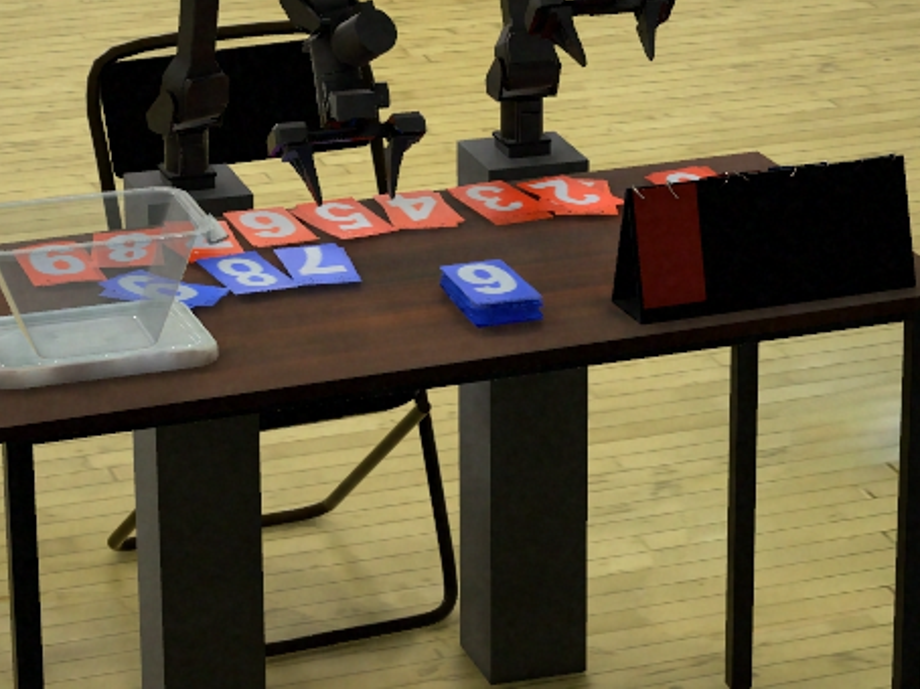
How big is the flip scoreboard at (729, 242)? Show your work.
Actual size ≈ 36.3 cm
Edges: (616, 258), (909, 217)
Size in pixels = √((909 - 616)² + (258 - 217)²) = 296 px
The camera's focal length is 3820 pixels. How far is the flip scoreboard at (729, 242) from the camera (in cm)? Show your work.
Depth = focal length · actual size / size in pixels = 3820 · 36.3 / 296 = 468.5 cm
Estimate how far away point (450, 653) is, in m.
5.38
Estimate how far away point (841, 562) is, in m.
5.69
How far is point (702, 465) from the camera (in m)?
6.07
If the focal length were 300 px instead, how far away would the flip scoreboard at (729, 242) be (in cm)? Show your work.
Depth = focal length · actual size / size in pixels = 300 · 36.3 / 296 = 36.8 cm
